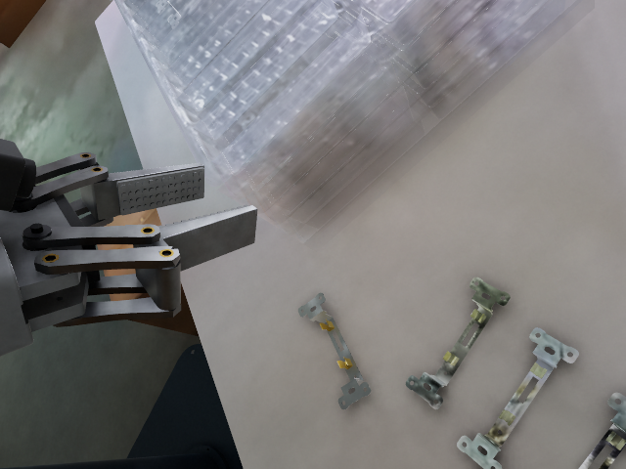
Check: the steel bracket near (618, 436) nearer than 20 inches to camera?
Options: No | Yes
Yes
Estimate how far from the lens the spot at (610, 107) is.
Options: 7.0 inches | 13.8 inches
13.8 inches
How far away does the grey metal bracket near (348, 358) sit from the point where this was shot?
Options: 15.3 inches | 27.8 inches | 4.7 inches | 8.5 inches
15.3 inches
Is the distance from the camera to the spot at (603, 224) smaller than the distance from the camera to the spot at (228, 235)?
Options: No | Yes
No
